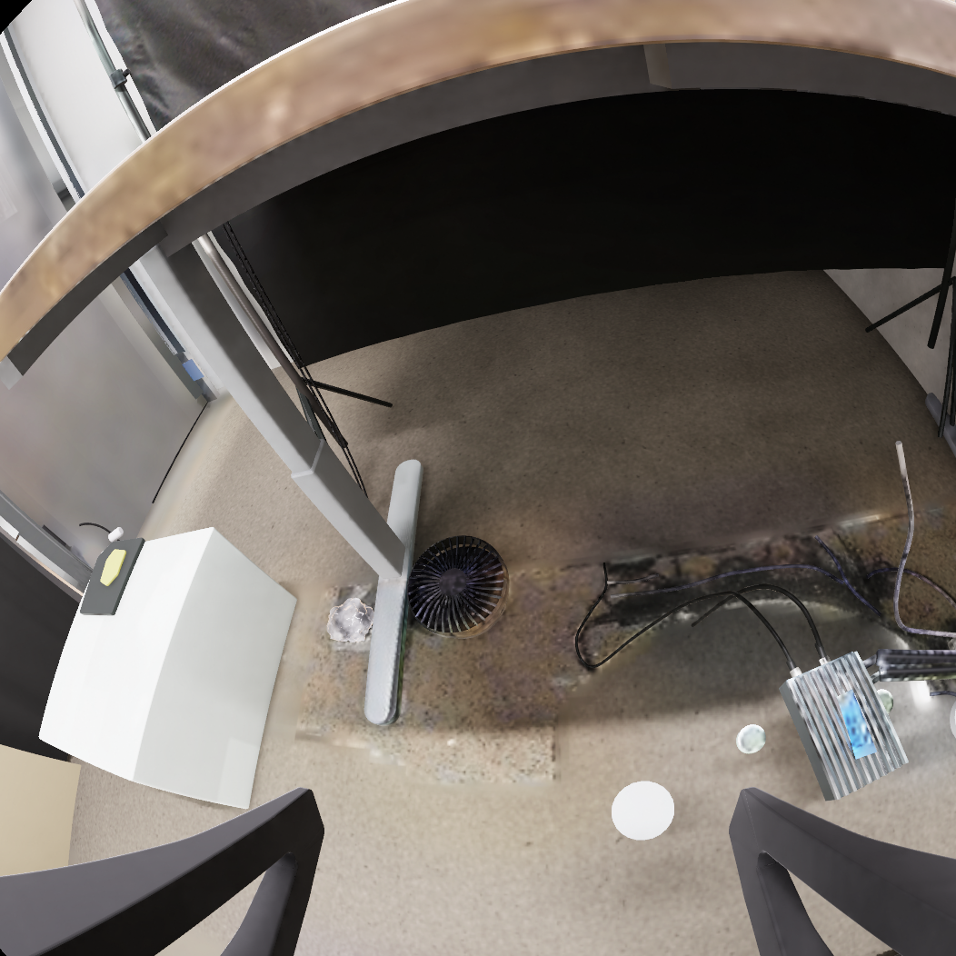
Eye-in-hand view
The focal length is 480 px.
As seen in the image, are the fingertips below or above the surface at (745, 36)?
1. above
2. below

2

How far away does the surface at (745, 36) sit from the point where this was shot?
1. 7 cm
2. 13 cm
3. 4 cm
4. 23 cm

1

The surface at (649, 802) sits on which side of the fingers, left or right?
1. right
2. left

1

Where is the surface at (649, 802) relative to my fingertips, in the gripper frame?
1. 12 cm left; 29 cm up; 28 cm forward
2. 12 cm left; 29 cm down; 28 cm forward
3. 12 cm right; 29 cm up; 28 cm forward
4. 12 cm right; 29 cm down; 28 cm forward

4

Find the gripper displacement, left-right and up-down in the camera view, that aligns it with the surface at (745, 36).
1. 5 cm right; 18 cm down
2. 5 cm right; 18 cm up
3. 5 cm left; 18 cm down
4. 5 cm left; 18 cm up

2

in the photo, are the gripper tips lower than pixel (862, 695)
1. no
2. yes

2

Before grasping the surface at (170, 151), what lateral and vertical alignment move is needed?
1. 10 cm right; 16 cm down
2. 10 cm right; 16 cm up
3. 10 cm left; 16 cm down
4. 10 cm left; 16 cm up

4

